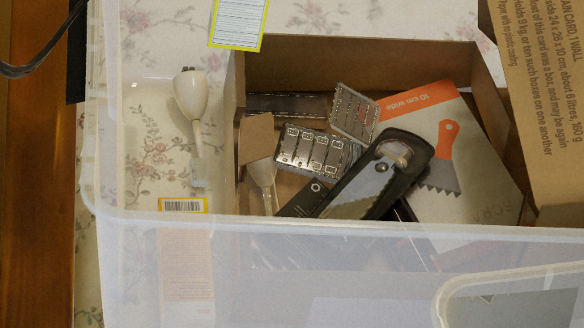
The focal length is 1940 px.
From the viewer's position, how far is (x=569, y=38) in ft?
5.821

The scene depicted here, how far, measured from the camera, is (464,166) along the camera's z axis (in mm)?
1922

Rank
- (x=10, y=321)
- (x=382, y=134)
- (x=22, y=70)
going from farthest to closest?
1. (x=382, y=134)
2. (x=10, y=321)
3. (x=22, y=70)

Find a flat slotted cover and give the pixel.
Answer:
(351, 121)

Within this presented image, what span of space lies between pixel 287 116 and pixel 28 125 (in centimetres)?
28.3

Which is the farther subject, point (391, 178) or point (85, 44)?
point (391, 178)

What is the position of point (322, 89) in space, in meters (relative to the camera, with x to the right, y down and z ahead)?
(0.032, -0.077, 2.002)

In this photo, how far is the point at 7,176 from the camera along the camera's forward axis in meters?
1.769

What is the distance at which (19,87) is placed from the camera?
183.1 cm

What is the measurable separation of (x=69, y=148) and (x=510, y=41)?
0.418 meters

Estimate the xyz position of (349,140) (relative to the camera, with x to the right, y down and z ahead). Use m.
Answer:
(0.057, -0.023, 1.930)

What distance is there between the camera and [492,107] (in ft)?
6.378

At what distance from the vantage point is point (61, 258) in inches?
67.77

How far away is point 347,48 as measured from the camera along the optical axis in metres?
1.942

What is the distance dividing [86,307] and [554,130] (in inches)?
18.51

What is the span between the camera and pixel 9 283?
1.701 metres

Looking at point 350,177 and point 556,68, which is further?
point 350,177

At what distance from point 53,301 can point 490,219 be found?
1.478 feet
